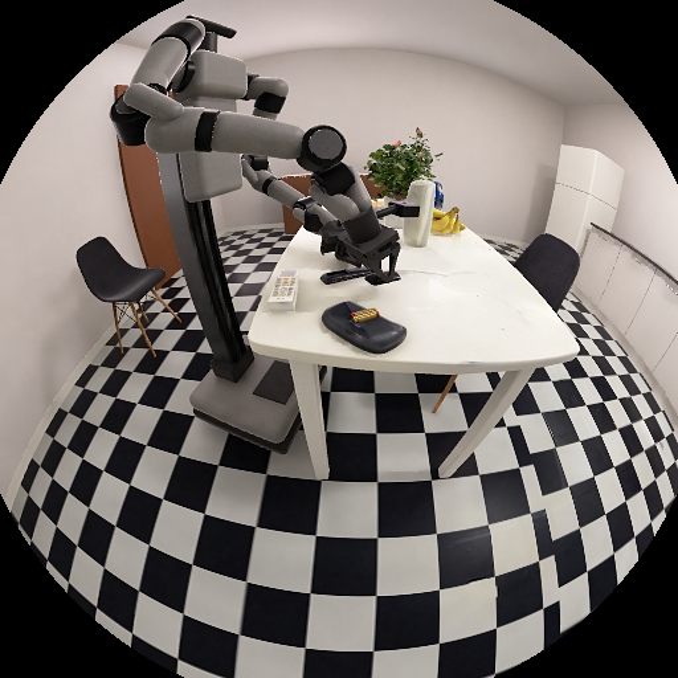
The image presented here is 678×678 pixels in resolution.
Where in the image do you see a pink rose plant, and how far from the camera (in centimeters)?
[404, 164], 65.1 centimeters

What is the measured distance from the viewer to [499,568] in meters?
0.529

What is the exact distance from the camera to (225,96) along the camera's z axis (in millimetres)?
391

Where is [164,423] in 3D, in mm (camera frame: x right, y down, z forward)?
(-878, 424, 1039)

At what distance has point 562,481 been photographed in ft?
2.407

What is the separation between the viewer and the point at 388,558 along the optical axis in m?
0.640

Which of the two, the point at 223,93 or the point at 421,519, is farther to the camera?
the point at 421,519

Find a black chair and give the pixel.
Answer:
(111, 289)

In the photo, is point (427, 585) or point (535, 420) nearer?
point (427, 585)

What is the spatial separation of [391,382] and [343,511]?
26.77 inches

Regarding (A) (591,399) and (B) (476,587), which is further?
(A) (591,399)

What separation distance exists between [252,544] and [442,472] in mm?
761

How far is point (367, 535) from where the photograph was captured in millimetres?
711

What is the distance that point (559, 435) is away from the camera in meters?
0.921

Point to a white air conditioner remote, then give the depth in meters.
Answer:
[288, 298], 0.435 meters

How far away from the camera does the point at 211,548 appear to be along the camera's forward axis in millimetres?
629

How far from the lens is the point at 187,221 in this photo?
59.8cm

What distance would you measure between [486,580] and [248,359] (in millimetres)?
1310

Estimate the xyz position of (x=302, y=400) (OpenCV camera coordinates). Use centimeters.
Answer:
(-8.0, 13.5, 54.9)

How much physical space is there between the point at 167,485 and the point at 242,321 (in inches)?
45.85
